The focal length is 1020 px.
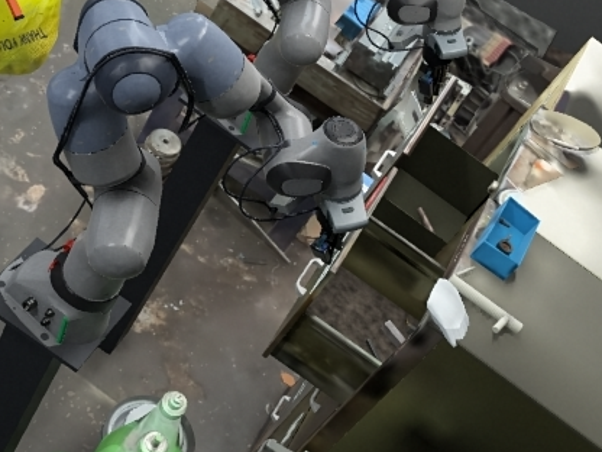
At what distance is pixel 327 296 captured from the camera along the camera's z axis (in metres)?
2.313

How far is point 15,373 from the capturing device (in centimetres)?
205.2

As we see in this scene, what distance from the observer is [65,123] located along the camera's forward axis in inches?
59.46

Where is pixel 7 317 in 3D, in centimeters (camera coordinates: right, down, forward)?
(-53.9, 16.9, 188.4)

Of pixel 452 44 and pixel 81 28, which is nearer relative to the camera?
pixel 81 28

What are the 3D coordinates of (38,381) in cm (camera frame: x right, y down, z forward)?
(-52.2, 31.0, 203.6)

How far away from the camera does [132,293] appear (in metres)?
3.014

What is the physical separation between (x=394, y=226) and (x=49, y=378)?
845 mm

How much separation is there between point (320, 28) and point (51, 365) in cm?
90.7

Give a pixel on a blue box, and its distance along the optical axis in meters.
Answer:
[520, 225], 2.110 meters

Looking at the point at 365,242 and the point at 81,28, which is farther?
the point at 365,242

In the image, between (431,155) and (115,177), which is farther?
(431,155)

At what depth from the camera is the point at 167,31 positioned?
1496 mm

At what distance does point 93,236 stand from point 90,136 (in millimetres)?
194

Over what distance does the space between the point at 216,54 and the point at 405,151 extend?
2.698ft

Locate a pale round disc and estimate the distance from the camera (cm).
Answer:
(550, 126), 240.9 cm

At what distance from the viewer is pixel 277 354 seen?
6.992ft

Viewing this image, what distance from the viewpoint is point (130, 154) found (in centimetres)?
159.8

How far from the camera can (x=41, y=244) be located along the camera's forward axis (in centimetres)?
201.5
